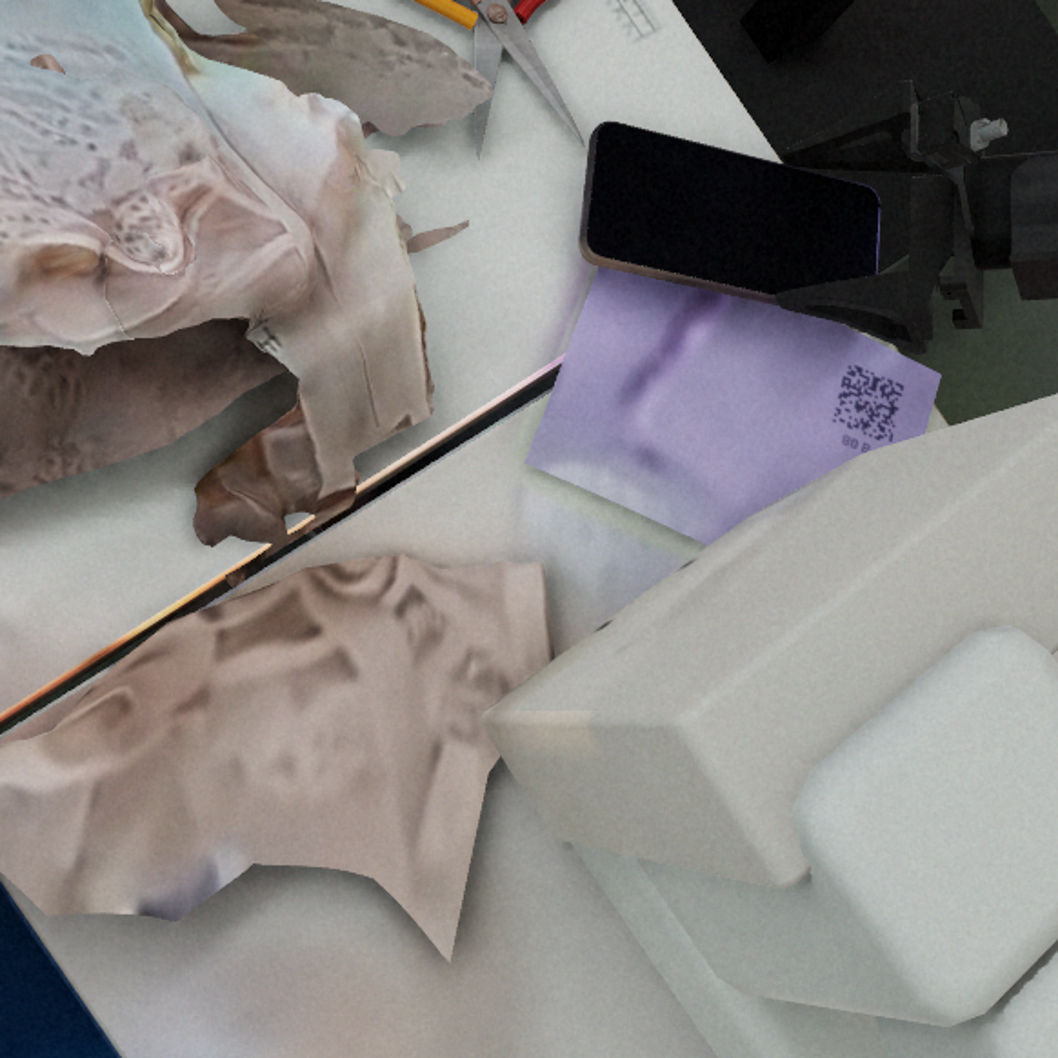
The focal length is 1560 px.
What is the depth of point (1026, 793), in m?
0.535
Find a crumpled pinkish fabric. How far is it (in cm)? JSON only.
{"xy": [299, 208], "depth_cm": 68.3}
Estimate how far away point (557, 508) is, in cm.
77.5
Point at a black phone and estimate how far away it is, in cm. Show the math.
Location: (668, 213)
Opposite edges: (583, 188), (877, 253)
Size in the image = sqrt((877 - 583)^2 + (253 - 188)^2) = 301 px
Physical size: about 16.5 cm
Depth = focal length * physical size / size in the image = 1560 * 16.5 / 301 = 85.5 cm
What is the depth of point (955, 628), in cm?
55.8
